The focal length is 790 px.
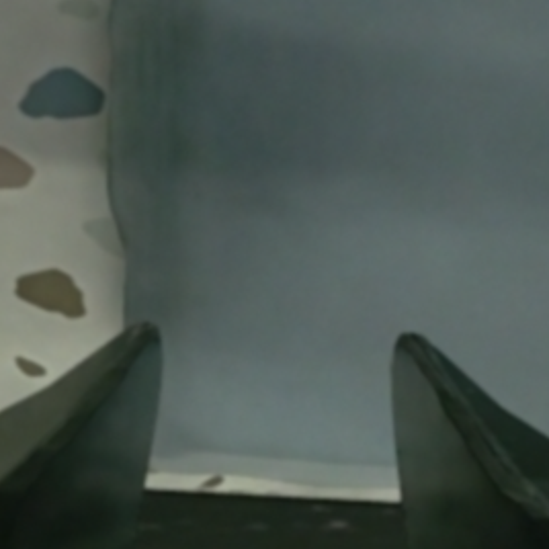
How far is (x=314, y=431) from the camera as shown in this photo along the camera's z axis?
0.785 ft

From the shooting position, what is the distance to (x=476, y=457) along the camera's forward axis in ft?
0.30

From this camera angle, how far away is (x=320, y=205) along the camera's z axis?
188 millimetres

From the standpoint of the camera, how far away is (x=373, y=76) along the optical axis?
6.62 inches

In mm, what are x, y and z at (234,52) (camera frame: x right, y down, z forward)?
(-8, -45, 163)

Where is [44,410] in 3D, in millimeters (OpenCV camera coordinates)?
(-29, 17, 99)

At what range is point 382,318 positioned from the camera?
21.2cm

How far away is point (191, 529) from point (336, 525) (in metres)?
0.05

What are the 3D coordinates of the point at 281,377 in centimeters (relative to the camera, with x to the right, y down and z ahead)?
(0.2, 2.9, 22.3)

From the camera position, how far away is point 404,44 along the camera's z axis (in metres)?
0.16

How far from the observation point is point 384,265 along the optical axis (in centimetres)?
20.1

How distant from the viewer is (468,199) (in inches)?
7.49

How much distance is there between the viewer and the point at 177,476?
0.26m
